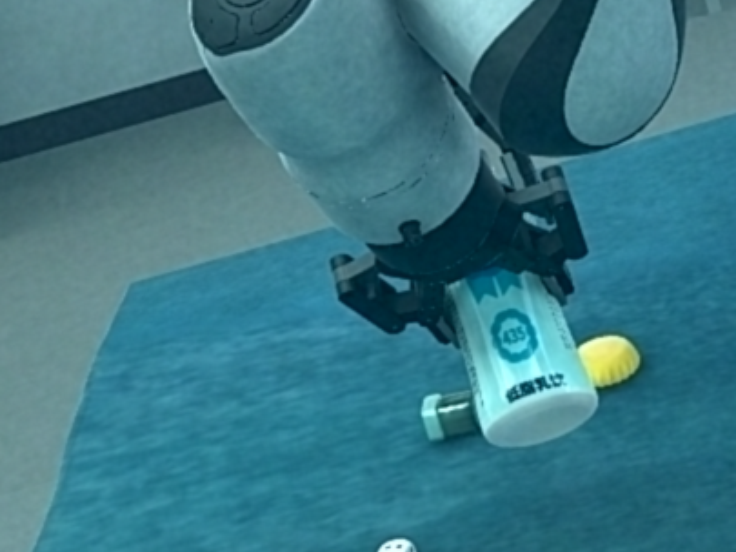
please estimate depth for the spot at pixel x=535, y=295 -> 121 cm
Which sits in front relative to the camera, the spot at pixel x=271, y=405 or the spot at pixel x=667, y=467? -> The spot at pixel x=667, y=467
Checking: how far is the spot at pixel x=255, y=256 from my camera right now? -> 189 cm
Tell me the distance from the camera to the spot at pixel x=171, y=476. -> 151 cm
